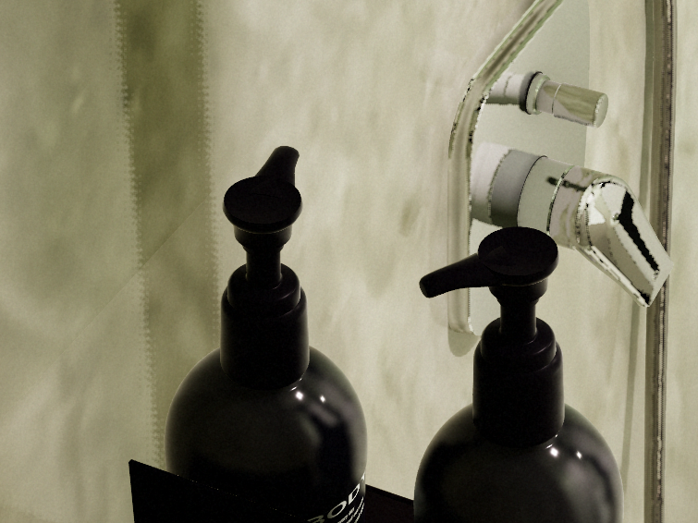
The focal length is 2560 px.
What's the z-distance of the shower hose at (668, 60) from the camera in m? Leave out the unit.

1.55

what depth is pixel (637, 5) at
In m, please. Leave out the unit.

1.52

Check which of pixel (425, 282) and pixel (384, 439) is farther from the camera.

pixel (384, 439)

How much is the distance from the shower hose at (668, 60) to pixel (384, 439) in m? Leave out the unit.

0.36

